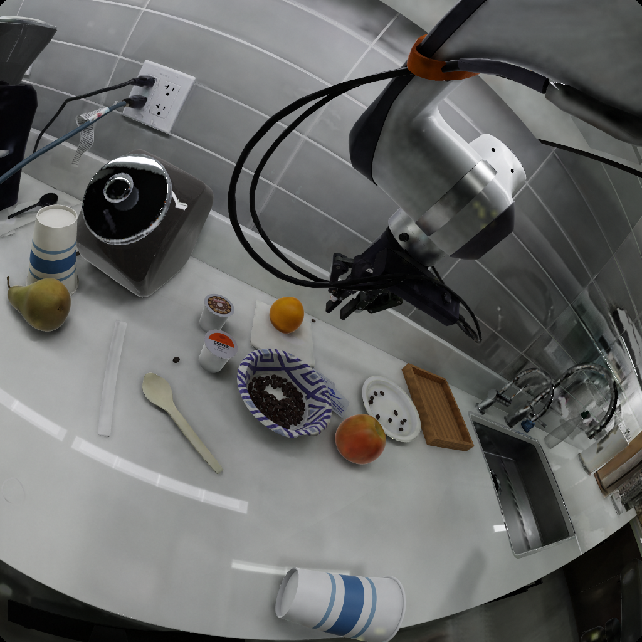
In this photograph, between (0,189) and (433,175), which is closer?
(433,175)

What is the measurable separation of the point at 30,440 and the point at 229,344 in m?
0.285

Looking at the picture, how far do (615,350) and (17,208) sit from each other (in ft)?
5.909

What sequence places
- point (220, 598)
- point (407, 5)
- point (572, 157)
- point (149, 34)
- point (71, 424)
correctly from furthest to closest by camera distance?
1. point (572, 157)
2. point (149, 34)
3. point (407, 5)
4. point (71, 424)
5. point (220, 598)

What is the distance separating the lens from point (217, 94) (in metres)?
0.412

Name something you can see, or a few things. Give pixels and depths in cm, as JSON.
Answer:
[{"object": "coffee pod", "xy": [213, 353], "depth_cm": 38.2}, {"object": "white plate", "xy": [411, 431], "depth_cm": 56.1}, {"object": "red apple", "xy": [356, 431], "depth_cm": 41.7}, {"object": "wooden tray", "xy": [420, 402], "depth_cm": 63.1}, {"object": "pear", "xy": [49, 300], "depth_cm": 26.1}, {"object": "blue patterned bowl", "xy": [313, 410], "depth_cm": 45.5}]

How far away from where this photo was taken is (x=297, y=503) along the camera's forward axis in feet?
1.113

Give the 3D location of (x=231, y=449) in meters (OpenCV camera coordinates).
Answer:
(-0.110, 0.157, 0.348)

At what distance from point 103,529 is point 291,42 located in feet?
2.274

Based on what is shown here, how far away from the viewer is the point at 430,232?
267 millimetres

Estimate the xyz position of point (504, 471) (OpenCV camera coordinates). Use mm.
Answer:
(667, 549, 900)

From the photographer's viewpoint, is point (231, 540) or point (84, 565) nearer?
point (84, 565)

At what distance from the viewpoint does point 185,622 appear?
16.9cm

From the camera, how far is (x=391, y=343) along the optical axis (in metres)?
0.726

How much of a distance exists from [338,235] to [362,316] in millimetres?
191

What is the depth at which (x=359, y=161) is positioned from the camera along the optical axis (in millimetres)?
261

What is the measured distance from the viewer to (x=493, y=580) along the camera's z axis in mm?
365

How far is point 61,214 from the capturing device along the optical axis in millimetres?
291
